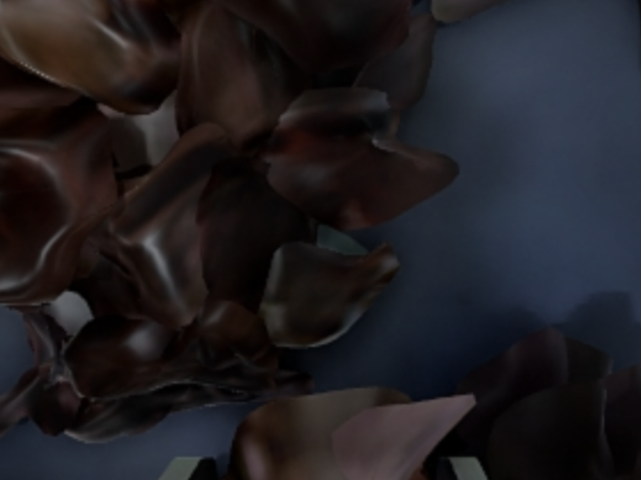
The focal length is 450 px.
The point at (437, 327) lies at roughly 6.7 inches from the camera.
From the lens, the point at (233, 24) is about 5.2 inches away.
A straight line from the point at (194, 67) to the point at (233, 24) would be 0.7 inches long.
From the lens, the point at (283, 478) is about 3.0 inches away.
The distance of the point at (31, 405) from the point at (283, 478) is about 4.4 inches.
